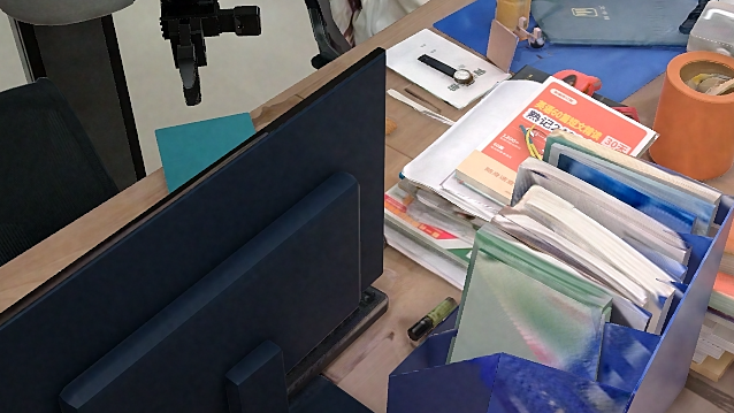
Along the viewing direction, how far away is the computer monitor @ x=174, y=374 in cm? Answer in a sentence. Relative to the camera, the computer monitor @ x=174, y=374 sits at a depth of 101cm.
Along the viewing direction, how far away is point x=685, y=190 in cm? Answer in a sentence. Relative to the camera, point x=685, y=190 sits at a depth of 113cm.
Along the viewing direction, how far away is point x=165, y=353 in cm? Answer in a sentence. Relative to the camera, point x=165, y=353 sits at a depth of 99cm.
